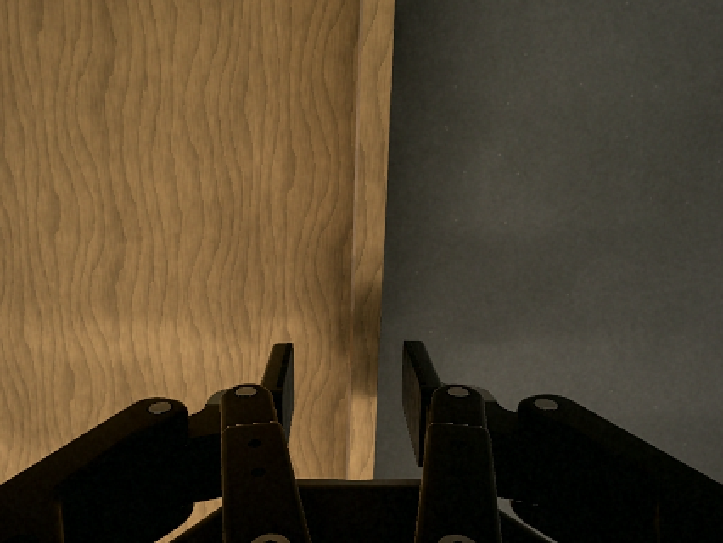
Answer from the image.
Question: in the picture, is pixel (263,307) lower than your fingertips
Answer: no

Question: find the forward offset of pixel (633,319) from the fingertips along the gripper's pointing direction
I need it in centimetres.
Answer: 3.0 cm

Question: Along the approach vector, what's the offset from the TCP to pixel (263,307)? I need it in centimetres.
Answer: 2.7 cm

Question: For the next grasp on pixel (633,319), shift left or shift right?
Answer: right

